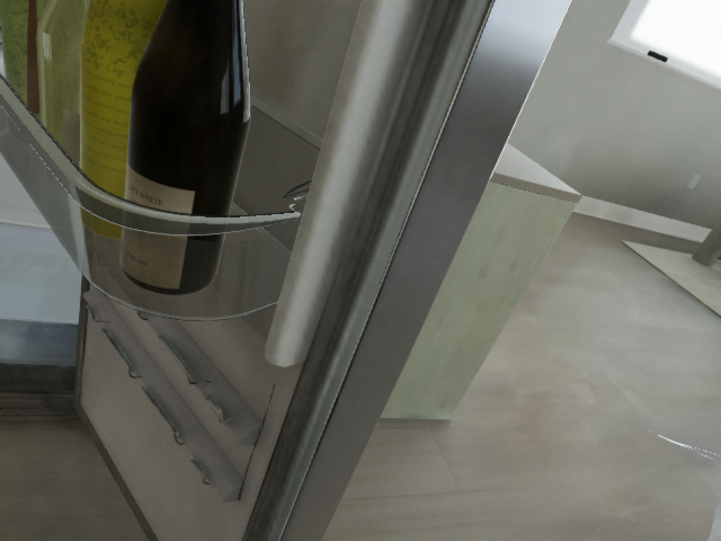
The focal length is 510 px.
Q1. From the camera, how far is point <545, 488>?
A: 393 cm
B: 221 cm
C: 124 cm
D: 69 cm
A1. C: 124 cm

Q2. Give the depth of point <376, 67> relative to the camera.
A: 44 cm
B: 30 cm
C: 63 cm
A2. B: 30 cm

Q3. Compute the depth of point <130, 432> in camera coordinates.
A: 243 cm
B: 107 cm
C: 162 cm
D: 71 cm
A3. D: 71 cm

